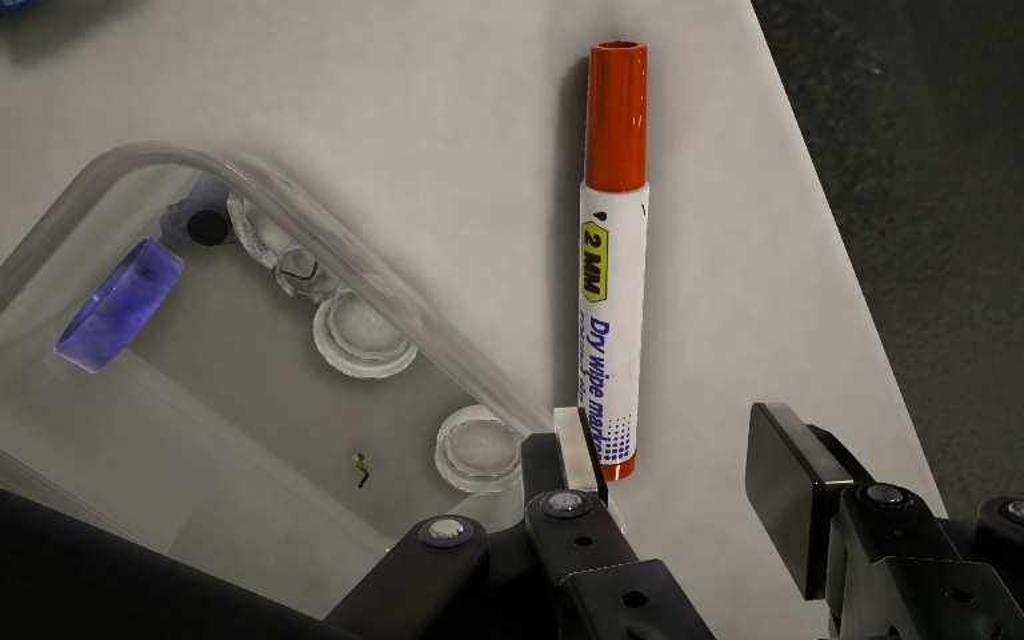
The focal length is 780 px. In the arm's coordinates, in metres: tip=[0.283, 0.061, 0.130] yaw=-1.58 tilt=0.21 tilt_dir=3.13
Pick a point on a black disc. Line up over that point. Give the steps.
Black disc: pixel (215, 228)
Spot straight below the gripper: (620, 301)
Error right in the picture: about -0.114 m
Error up in the picture: about 0.024 m
Picture right, in the arm's axes = (cos(yaw), sin(yaw)) = (cos(-1.58), sin(-1.58)) = (-0.009, -1.000)
Picture up, in the arm's axes = (-sin(yaw), cos(yaw)) = (1.000, -0.009)
Move = error right * picture right + error up * picture up = -0.114 * (-0.009, -1.000) + 0.024 * (1.000, -0.009) = (0.025, 0.114) m
Goal = tip + move = (0.283, 0.061) + (0.025, 0.114) = (0.308, 0.175) m
Length of the move = sqrt(0.025^2 + 0.114^2) = 0.117 m
Already lined up (within 0.02 m)? 0.117 >= 0.02, so no
